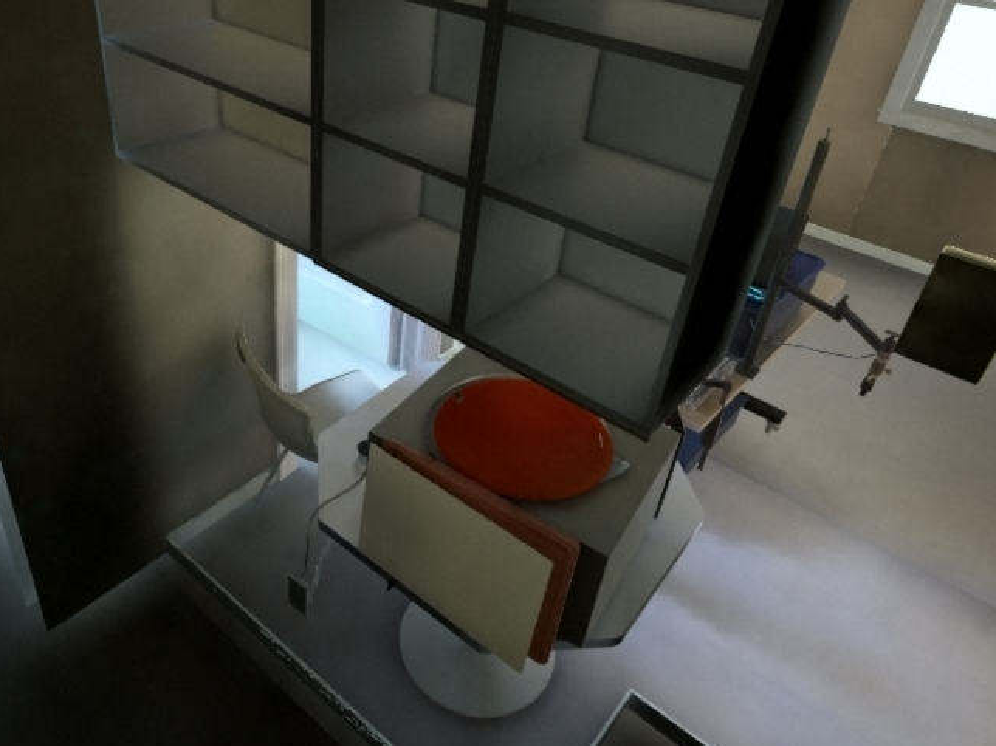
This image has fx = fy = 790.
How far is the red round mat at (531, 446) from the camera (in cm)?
170.8
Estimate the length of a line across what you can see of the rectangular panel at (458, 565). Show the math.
Physical size ≈ 44.5 cm
Edges: (362, 502), (537, 618)
Size in pixels = √((537 - 362)² + (618 - 502)²) = 210 px
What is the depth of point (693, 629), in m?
2.52
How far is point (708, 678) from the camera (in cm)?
237.7
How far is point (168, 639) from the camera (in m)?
2.36
